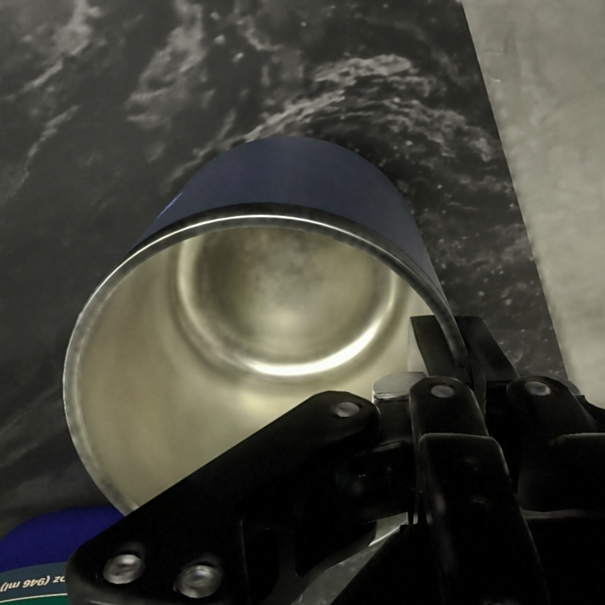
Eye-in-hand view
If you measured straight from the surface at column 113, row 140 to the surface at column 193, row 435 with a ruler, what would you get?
111 millimetres
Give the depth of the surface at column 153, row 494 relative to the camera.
165 millimetres
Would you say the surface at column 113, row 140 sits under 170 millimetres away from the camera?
no
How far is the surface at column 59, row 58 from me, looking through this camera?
228 millimetres
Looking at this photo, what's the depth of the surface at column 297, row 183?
154 millimetres
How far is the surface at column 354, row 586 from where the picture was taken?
83 millimetres
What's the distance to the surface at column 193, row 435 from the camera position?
195 millimetres
